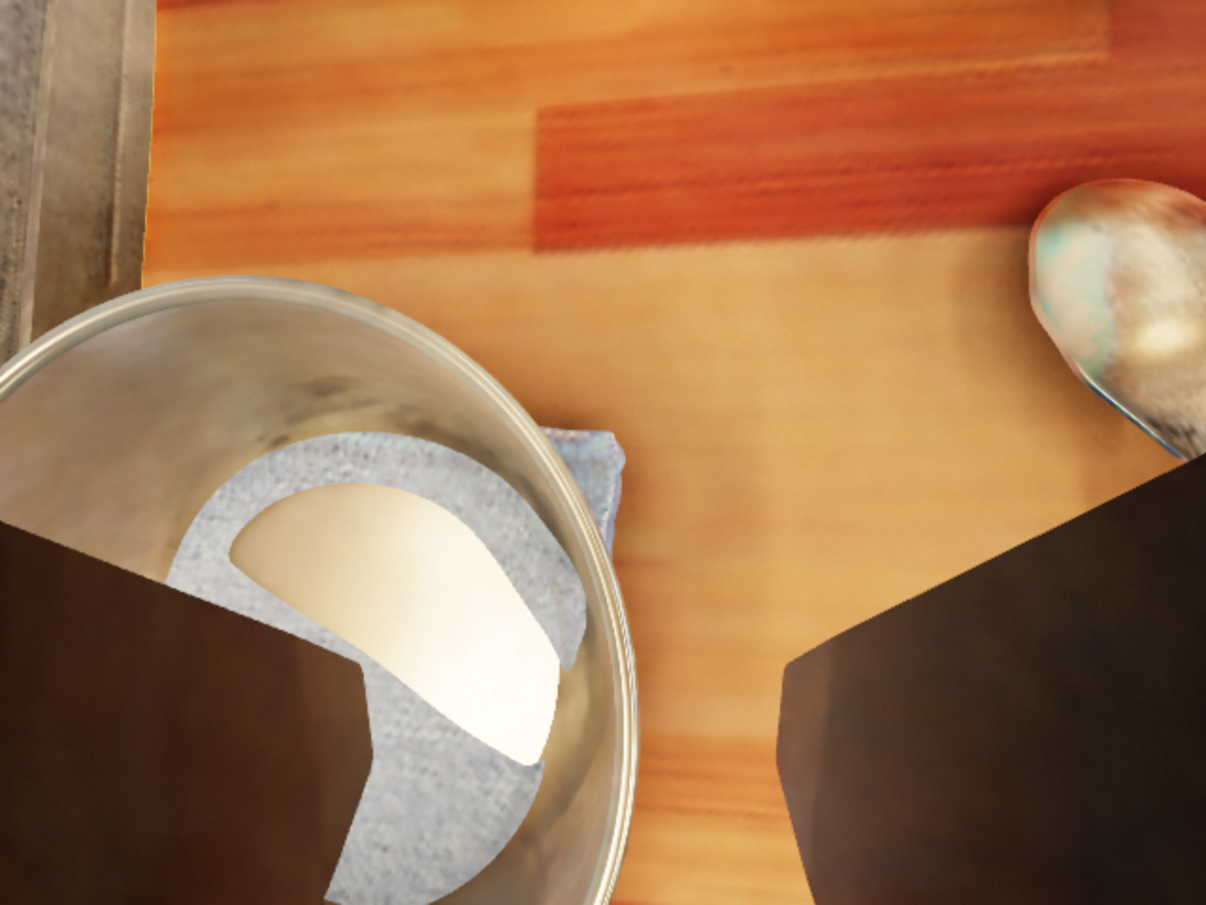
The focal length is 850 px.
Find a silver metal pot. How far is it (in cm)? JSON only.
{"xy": [326, 362], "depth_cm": 14.2}
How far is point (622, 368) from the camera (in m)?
0.159
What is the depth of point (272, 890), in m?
0.059
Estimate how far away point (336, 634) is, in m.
0.155
